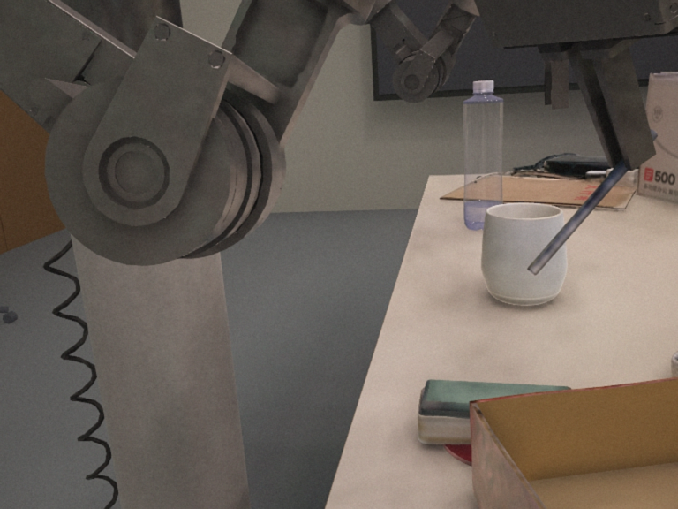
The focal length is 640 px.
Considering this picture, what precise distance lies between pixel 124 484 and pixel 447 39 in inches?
31.03

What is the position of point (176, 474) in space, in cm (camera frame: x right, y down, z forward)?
(-18.5, 25.1, 73.2)

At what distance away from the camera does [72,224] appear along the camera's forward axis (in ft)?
0.737

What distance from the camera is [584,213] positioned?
454mm

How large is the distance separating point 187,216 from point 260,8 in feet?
0.513

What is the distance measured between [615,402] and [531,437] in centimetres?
5.6

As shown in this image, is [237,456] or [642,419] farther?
[237,456]

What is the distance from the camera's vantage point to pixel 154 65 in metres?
0.212

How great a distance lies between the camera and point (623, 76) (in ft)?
1.392

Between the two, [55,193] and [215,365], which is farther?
[215,365]

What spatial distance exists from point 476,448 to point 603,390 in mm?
87

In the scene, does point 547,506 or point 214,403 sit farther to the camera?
point 214,403

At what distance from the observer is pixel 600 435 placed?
40.9 centimetres

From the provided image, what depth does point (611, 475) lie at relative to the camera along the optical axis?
41.6 cm

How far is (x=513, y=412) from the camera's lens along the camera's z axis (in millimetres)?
396

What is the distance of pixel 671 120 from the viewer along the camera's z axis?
113.7 cm

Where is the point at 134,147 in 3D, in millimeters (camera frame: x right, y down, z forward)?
(-69, -36, 218)
